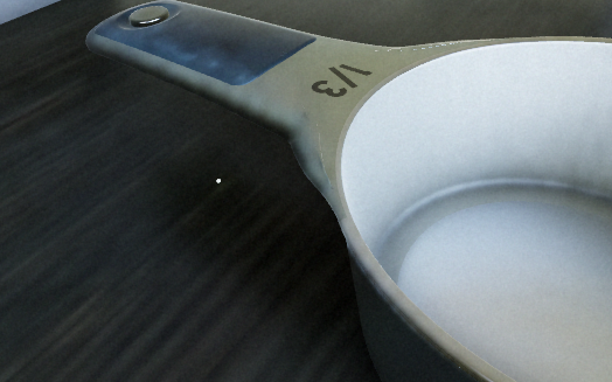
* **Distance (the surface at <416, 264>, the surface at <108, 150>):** 76 millimetres
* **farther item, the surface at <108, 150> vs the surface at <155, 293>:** The surface at <108, 150>
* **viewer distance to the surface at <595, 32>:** 143 millimetres
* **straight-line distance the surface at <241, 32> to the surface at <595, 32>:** 108 millimetres
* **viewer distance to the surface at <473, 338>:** 75 millimetres
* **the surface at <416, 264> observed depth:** 85 millimetres
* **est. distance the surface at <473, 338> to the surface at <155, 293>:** 50 millimetres
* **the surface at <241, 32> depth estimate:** 89 millimetres
